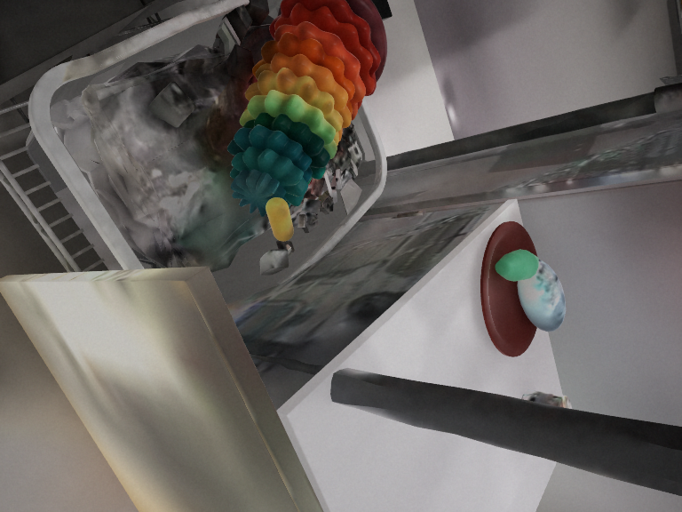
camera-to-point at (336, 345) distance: 35.7 cm.
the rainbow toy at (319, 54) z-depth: 47.6 cm.
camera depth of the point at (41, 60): 39.5 cm.
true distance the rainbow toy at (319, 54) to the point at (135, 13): 19.0 cm.
